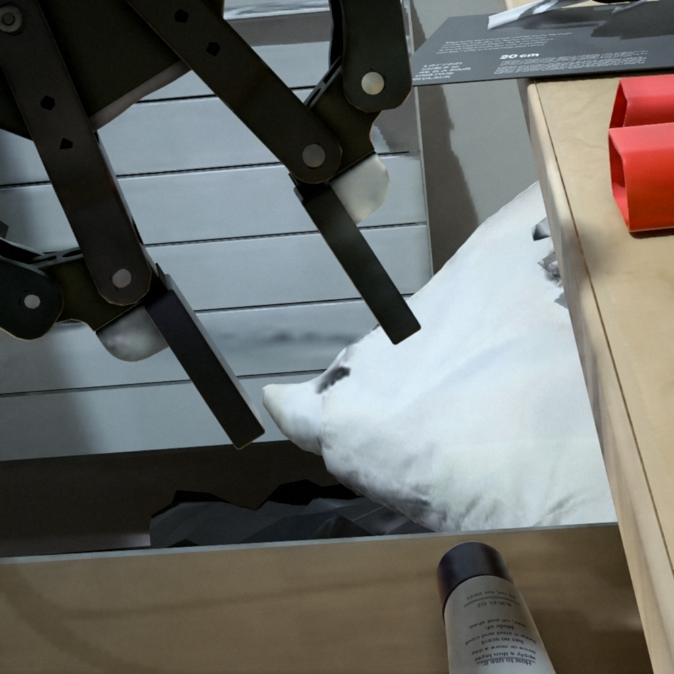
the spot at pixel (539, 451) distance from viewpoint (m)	1.8
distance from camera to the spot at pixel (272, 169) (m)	2.3
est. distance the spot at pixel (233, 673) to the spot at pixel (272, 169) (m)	1.8
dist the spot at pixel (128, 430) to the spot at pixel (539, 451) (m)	0.7
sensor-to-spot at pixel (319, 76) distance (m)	2.3
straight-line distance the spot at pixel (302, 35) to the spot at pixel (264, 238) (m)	0.2
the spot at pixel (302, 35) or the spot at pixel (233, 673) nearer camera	spot at pixel (233, 673)
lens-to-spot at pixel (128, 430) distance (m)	2.4
